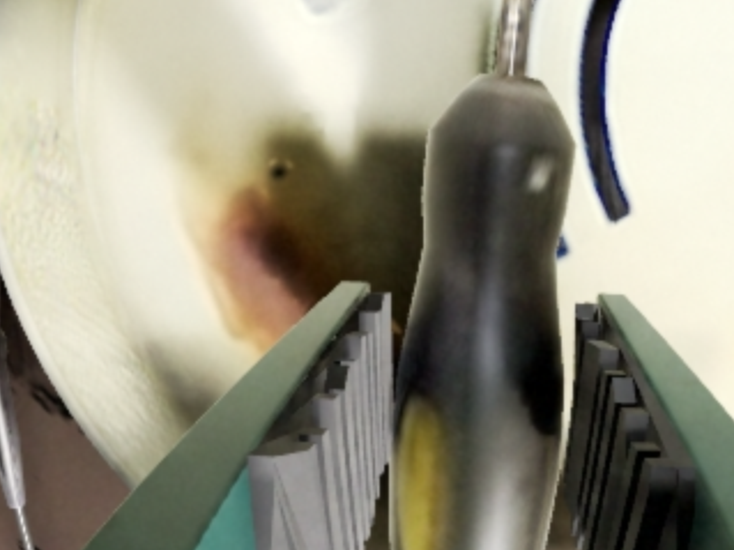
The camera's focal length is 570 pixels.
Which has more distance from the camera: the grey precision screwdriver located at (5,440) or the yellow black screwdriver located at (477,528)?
the grey precision screwdriver

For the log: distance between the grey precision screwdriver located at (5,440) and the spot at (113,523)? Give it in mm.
108 mm

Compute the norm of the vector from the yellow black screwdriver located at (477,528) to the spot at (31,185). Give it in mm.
84 mm

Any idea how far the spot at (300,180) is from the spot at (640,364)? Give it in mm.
60 mm

